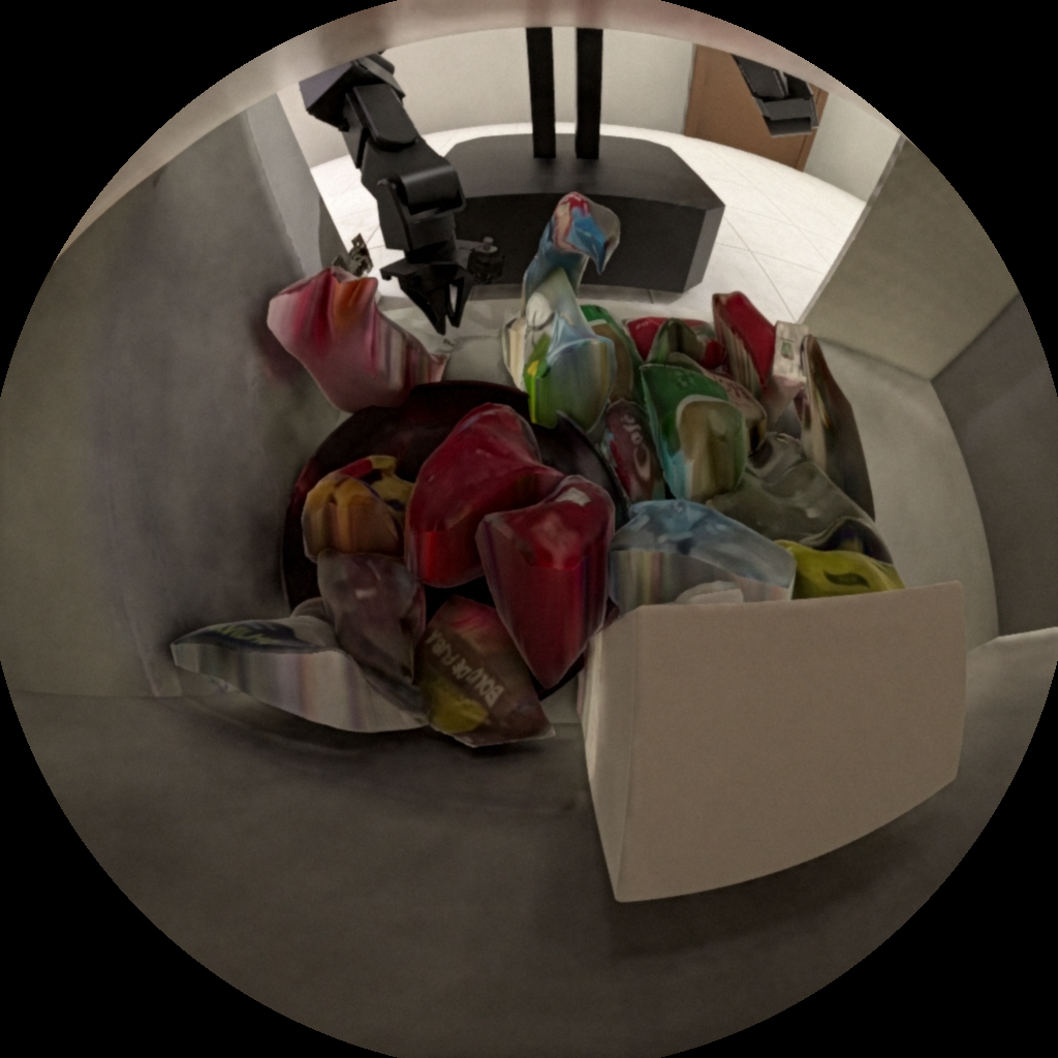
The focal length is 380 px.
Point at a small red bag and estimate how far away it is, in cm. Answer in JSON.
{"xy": [527, 565], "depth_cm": 19.4}
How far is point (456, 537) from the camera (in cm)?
25.3
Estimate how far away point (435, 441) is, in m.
0.371
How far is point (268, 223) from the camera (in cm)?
20.4
